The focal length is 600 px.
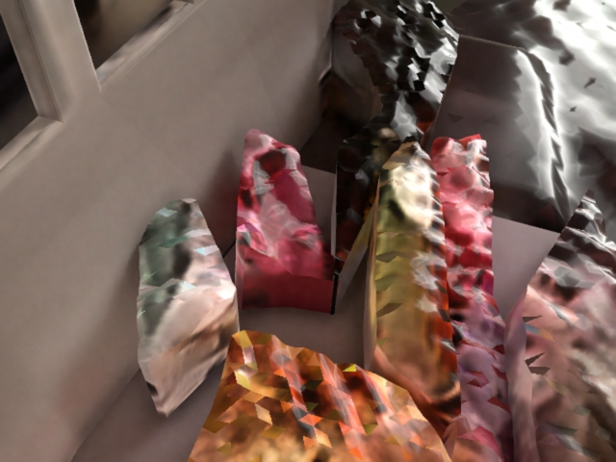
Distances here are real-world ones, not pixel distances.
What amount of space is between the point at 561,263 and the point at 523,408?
2.49 inches

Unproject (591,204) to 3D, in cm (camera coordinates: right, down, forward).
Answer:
(12.5, -1.2, 26.6)

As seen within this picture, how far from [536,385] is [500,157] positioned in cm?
17.7

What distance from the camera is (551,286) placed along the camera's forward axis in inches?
8.96

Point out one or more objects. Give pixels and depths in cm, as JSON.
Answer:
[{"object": "snack packet", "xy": [175, 345], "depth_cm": 20.7}]

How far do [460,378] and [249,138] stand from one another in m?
0.137

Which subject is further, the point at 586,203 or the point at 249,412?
the point at 586,203

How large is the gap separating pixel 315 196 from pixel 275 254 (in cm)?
7.9

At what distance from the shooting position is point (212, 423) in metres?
0.177

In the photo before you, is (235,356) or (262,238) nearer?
(235,356)

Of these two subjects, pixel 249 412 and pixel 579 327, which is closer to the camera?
pixel 249 412

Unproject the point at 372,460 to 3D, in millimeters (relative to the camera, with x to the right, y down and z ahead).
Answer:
(19, 68, 178)

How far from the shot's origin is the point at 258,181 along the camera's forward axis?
0.262m

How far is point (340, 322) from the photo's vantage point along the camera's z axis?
0.264 m

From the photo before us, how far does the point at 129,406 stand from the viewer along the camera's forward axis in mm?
233

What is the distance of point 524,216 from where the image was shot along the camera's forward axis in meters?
0.321

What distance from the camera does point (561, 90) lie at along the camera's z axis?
0.426 metres

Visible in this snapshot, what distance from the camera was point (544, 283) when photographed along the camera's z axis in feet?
0.749
